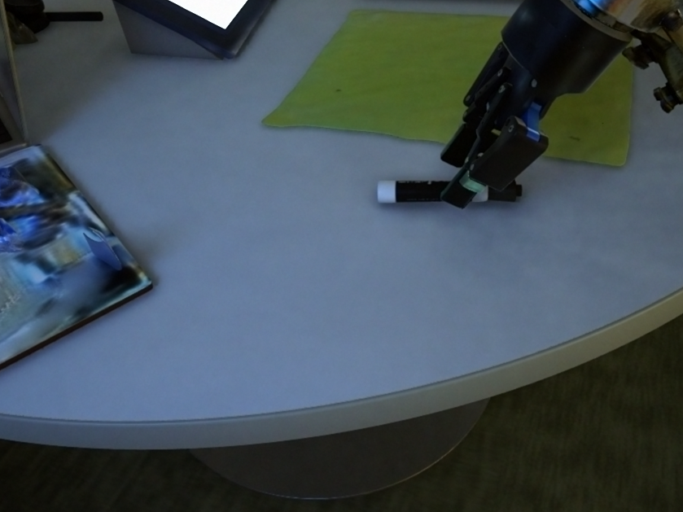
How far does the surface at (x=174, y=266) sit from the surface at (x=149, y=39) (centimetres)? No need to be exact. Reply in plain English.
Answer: Measured point to point, the surface at (x=149, y=39) and the surface at (x=174, y=266) are 45 centimetres apart.
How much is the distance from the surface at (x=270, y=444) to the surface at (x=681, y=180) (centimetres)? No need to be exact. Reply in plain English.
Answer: Measured in 3D, the distance from the surface at (x=270, y=444) to the surface at (x=681, y=180) is 89 centimetres.
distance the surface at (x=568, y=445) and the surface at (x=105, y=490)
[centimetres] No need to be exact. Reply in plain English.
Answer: The direct distance between the surface at (x=568, y=445) and the surface at (x=105, y=490) works out to 84 centimetres.
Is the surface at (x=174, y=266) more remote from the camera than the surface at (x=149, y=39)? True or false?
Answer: false
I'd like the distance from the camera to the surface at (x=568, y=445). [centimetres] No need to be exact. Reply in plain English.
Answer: The depth at the surface at (x=568, y=445) is 117 centimetres.
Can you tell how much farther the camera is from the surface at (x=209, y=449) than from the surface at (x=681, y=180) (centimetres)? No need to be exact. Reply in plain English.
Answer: Taking the surface at (x=681, y=180) as the reference, the surface at (x=209, y=449) is farther away by 67 centimetres.
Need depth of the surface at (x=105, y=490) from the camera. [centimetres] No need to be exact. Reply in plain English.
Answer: The distance between the lens and the surface at (x=105, y=490) is 118 centimetres.
